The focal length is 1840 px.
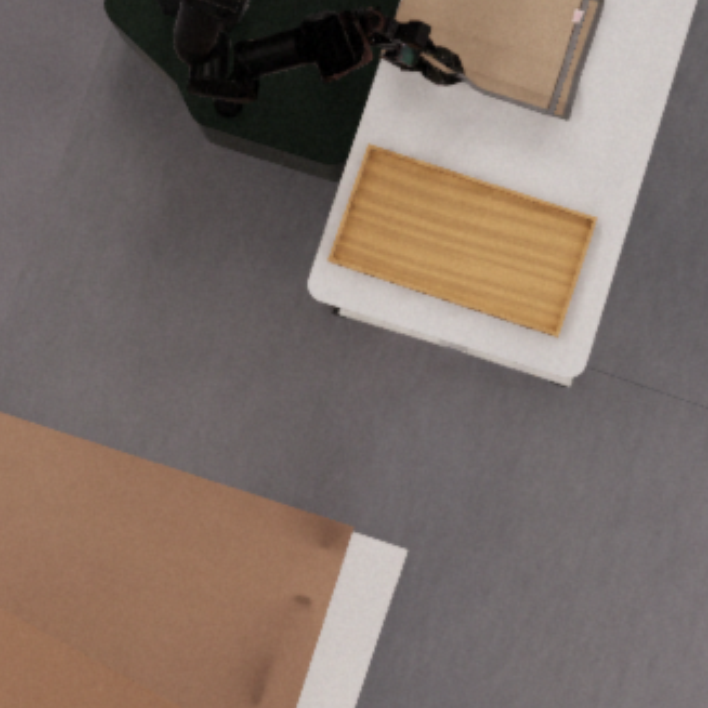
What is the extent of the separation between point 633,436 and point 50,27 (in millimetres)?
1810

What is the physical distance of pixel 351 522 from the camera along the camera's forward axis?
4.532m

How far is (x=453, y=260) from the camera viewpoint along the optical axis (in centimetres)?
379.5

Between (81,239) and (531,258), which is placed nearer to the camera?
(531,258)

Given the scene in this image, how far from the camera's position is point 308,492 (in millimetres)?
4546

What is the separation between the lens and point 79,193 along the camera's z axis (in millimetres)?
4667

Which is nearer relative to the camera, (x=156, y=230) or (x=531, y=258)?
(x=531, y=258)

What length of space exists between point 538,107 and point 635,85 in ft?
0.778

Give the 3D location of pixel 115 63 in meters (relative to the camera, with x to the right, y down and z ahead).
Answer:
(-0.610, -0.742, 4.704)

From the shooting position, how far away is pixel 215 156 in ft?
15.295

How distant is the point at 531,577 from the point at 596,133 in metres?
1.212

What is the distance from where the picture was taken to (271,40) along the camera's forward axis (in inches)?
141.01

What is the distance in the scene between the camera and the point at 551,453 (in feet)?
14.861

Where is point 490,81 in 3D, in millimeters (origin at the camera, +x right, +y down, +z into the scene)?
(282, -564, 3785)

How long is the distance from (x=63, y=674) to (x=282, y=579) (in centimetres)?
57.4

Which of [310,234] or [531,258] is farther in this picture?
[310,234]

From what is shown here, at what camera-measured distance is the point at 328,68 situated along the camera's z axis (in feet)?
11.607
